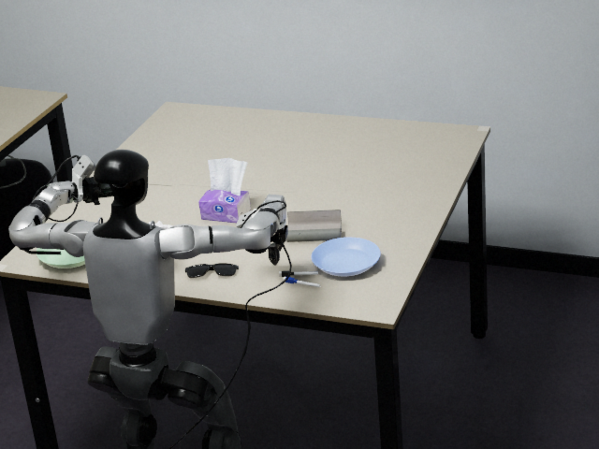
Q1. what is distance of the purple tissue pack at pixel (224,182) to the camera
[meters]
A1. approximately 4.09 metres

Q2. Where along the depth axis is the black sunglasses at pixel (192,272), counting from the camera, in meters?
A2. approximately 3.83 metres

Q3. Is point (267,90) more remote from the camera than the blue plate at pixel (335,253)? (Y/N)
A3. Y

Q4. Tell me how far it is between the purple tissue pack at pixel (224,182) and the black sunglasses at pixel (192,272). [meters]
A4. approximately 0.37 metres

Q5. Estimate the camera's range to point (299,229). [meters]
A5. approximately 3.96 metres

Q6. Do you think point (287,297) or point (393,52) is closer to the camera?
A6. point (287,297)

